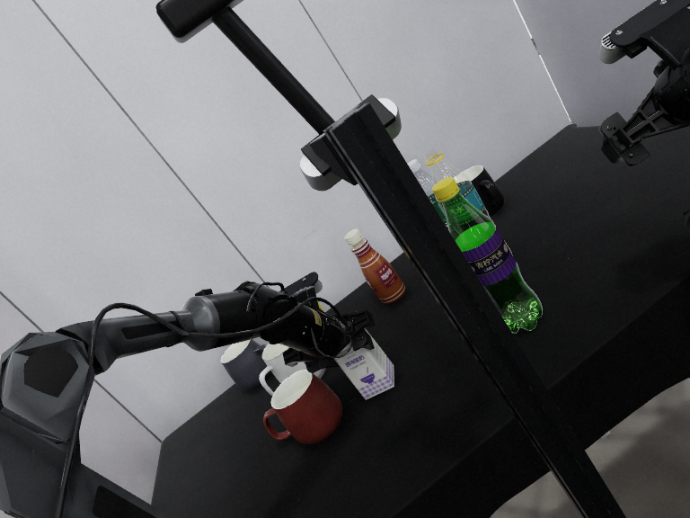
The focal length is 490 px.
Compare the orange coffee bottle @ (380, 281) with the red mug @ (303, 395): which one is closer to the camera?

the red mug

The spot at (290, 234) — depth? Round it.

107 centimetres

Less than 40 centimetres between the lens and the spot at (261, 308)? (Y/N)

N

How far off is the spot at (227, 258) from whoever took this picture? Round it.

105 centimetres

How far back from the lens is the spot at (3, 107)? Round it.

88 centimetres

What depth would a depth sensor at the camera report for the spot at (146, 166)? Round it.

96 centimetres

